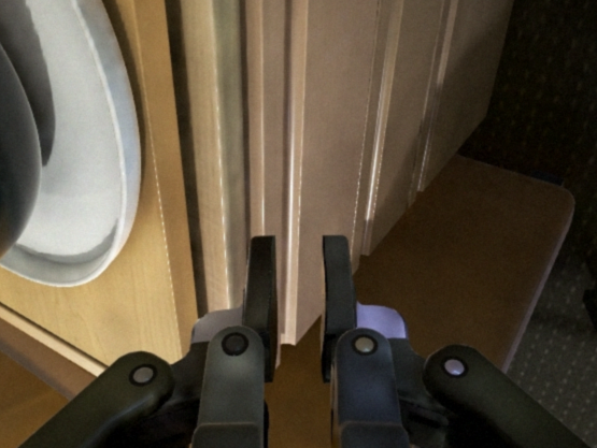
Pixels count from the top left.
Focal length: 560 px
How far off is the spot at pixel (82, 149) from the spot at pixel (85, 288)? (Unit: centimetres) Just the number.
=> 12.5
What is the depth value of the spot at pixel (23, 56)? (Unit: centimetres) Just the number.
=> 26.1
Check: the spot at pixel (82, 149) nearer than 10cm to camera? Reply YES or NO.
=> NO
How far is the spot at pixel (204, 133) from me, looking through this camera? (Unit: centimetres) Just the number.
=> 27.8
